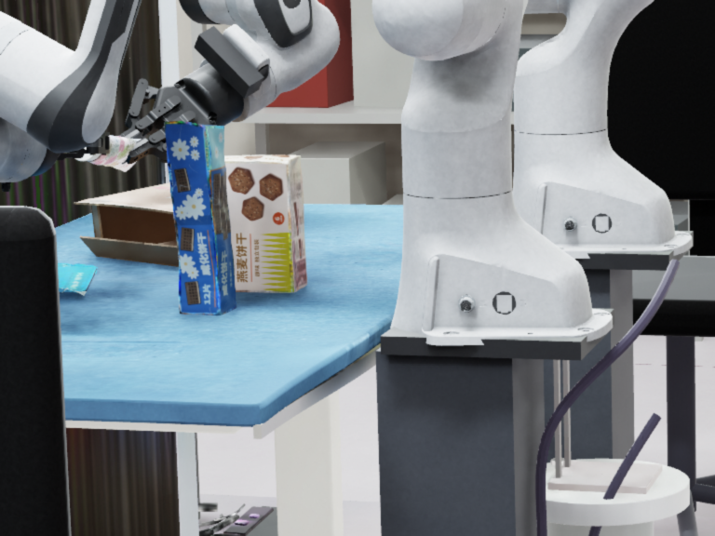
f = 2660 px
**Question:** How far away from the viewer does the blue cookie box near (201, 218) sit?
a. 5.72 meters b. 2.85 meters c. 1.42 meters d. 0.71 meters
**Answer:** b

**Question:** farther from camera: the point at (547, 309) or the point at (546, 72)?
a. the point at (547, 309) b. the point at (546, 72)
**Answer:** b

**Question:** Guess how far the flat blue packaging near (78, 280) is from the lens.
a. 3.09 meters b. 1.93 meters c. 1.20 meters d. 4.94 meters
**Answer:** a

**Question:** Ranking the point at (59, 316) and the point at (103, 111) by distance from the camera, which comes out farther?
a. the point at (59, 316) b. the point at (103, 111)
**Answer:** b

**Question:** From the flat blue packaging near (78, 280), how far is the blue cookie box near (201, 218)?
a. 0.29 meters b. 0.10 meters c. 0.17 meters
**Answer:** a

**Question:** Distance of the point at (605, 57) from the lens?
a. 7.30 meters b. 4.76 meters c. 2.02 meters d. 3.10 meters
**Answer:** d

**Question:** the depth at the point at (527, 139)?
a. 1.67 meters b. 3.12 meters c. 0.90 meters
**Answer:** b

